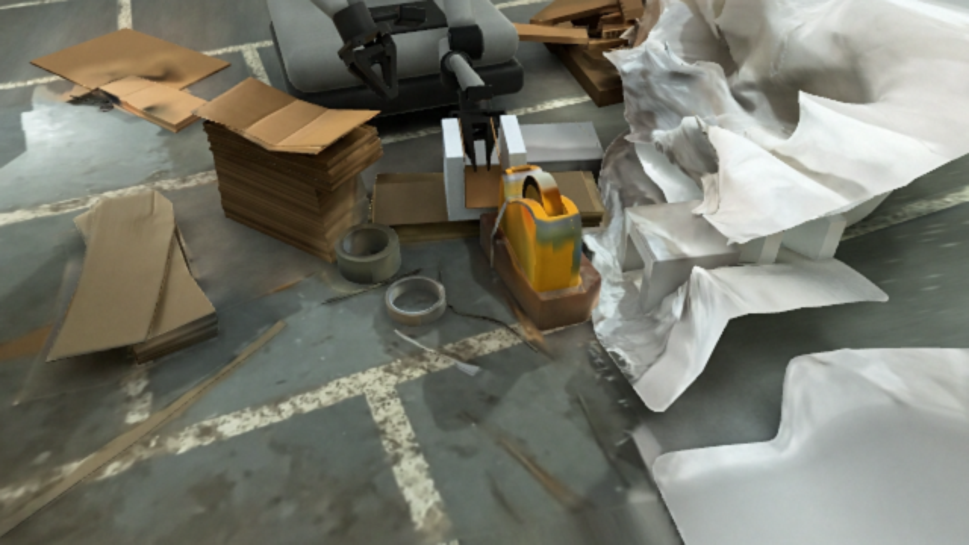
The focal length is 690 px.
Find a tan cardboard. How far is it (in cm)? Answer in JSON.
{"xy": [118, 300], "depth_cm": 100.8}
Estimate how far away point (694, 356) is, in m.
0.867
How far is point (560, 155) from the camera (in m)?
1.337
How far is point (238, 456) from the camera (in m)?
0.854
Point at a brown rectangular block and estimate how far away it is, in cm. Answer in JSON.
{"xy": [538, 306], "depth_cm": 98.9}
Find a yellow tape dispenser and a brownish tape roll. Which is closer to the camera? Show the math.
Yellow tape dispenser: pixel (545, 238), depth ≈ 92.3 cm
Brownish tape roll: pixel (353, 264), depth ≈ 107.2 cm
Compare the depths: 92.3 < 107.2
Closer to the camera: yellow tape dispenser
